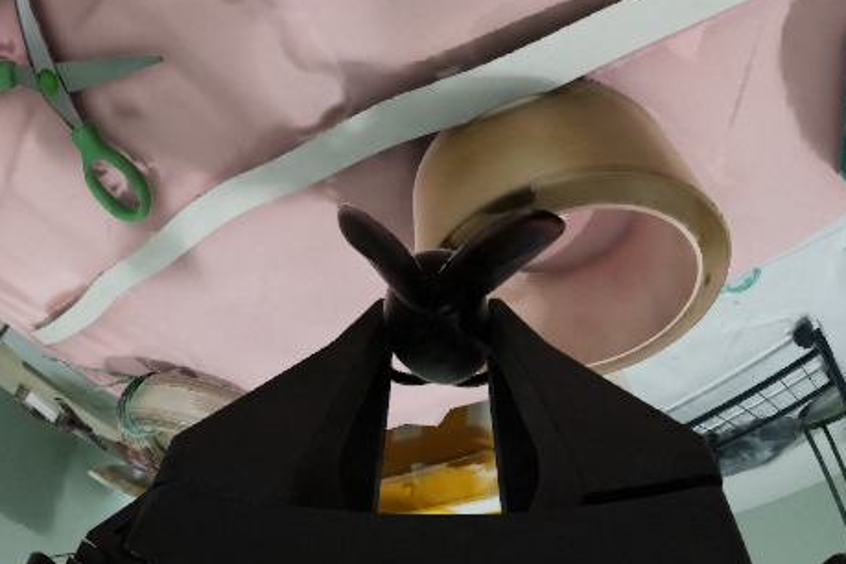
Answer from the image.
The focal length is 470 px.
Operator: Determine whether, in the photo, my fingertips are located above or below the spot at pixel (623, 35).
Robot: below
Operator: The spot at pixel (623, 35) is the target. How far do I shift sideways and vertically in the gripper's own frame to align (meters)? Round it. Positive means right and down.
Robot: [0.05, -0.07]
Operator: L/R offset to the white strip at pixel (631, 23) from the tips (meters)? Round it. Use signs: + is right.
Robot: 0.05
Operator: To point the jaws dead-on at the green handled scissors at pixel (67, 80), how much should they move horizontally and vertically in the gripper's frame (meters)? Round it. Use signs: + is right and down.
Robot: [-0.14, -0.07]
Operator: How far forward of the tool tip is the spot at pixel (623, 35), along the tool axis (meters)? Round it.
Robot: 0.03
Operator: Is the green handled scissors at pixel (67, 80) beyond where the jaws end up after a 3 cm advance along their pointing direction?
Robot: yes
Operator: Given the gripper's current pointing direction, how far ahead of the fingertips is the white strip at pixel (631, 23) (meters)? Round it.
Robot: 0.03
